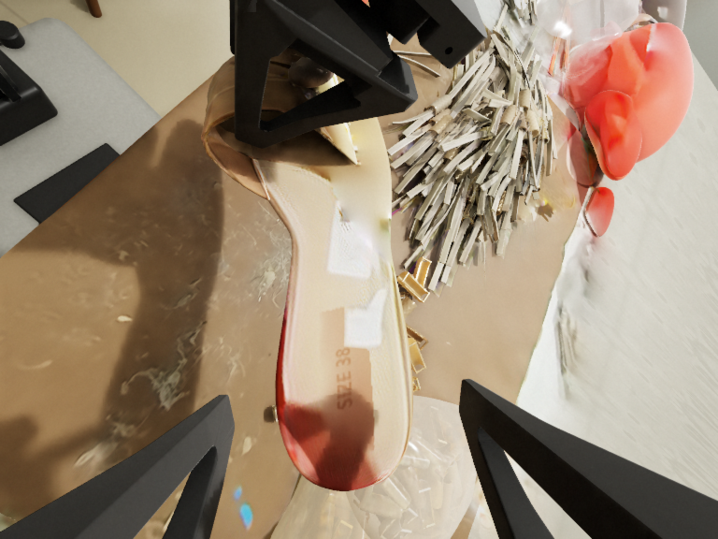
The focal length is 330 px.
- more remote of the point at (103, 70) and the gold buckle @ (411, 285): The point at (103, 70)
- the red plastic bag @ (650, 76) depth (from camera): 48.5 centimeters
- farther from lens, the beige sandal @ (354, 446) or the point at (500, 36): The point at (500, 36)
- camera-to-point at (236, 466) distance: 26.7 centimeters
